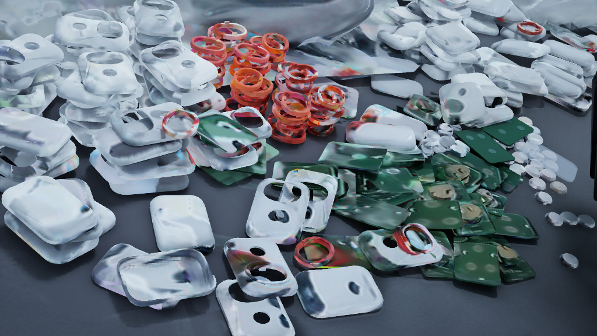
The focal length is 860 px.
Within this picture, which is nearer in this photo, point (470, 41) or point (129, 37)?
point (129, 37)

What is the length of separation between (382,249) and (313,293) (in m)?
0.064

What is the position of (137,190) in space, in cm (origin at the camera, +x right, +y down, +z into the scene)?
(-10.5, 1.5, 56.2)

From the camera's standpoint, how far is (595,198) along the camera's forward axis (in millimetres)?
623

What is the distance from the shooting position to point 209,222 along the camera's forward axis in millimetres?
550

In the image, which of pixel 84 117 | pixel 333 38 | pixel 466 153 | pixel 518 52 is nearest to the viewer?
pixel 84 117

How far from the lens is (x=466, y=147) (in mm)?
683

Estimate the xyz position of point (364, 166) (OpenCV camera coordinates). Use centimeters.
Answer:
(4.7, -0.1, 62.4)

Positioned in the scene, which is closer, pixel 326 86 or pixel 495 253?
pixel 495 253

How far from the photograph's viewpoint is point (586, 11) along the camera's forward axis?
0.912m

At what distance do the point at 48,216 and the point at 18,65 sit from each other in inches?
5.07

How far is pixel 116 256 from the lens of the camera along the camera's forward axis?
0.504m

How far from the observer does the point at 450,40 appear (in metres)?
0.774

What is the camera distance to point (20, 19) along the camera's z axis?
0.662 m

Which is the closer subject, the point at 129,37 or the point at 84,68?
the point at 84,68

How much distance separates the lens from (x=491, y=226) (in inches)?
23.66

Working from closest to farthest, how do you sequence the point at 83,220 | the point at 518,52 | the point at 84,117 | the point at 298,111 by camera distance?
the point at 83,220 → the point at 84,117 → the point at 298,111 → the point at 518,52

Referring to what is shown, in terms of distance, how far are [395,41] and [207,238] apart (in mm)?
329

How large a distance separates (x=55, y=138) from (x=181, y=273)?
12.5cm

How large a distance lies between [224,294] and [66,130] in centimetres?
15.4

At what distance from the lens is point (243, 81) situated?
65.5 centimetres

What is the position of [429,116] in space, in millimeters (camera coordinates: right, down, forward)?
(108, -42, 712)

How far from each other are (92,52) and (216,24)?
0.135 meters
